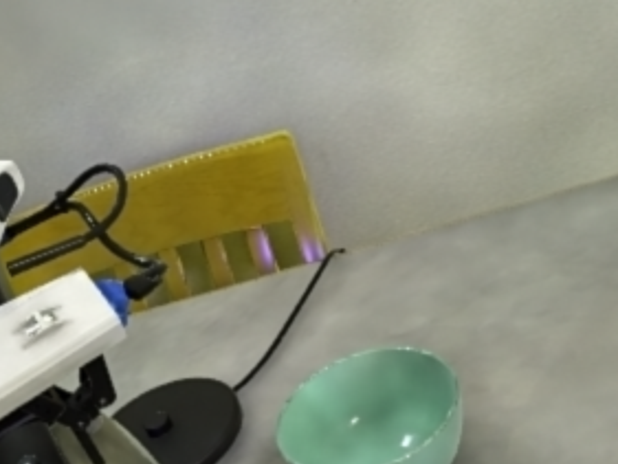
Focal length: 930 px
By my estimate, the mint green bowl seen at 357,410 is 31 inches from the camera.
The nearer to the camera, of the point at 199,207 and the point at 533,282, is the point at 533,282.
A string stretched from the point at 3,377 to the point at 434,421 would measure 17 inches.
From where the picture was taken, the point at 434,421 is about 30 inches away.
The distance between the lens and the point at 3,377 is 16 inches.
